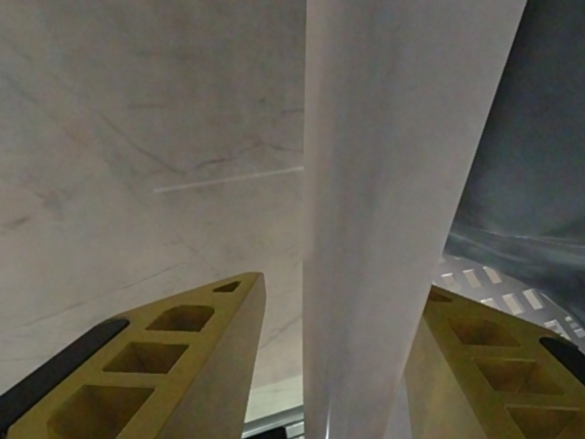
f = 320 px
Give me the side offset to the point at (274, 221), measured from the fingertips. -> Left: 0.029m.
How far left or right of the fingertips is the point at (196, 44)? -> Left: 0.047m.
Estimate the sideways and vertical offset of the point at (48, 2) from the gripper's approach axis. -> Left: 0.082m, then up: 0.072m.
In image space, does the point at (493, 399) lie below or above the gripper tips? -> Below.
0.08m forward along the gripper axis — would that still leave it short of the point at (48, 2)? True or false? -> False.
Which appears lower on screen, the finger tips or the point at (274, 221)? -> The finger tips.
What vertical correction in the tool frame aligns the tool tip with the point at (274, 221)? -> Down: 0.019m.
